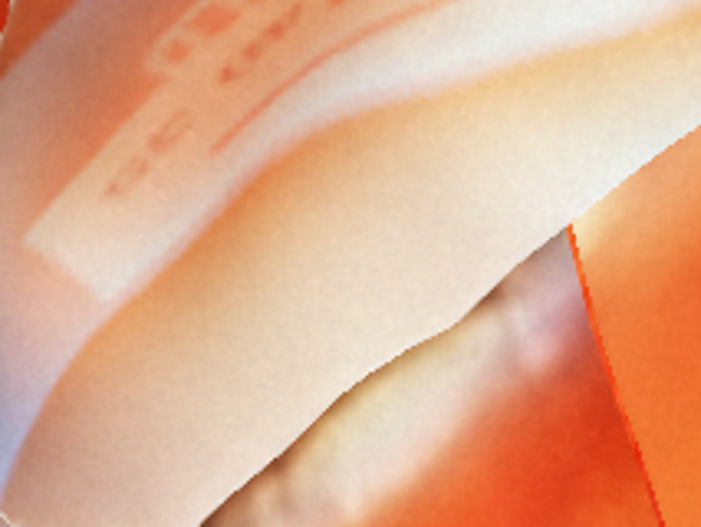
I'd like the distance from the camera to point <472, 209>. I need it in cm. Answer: 25.1
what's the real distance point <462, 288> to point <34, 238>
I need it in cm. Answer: 6.2
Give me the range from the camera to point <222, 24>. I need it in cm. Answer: 26.8
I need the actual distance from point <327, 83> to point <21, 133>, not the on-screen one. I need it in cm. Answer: 5.1
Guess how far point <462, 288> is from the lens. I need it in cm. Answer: 25.4
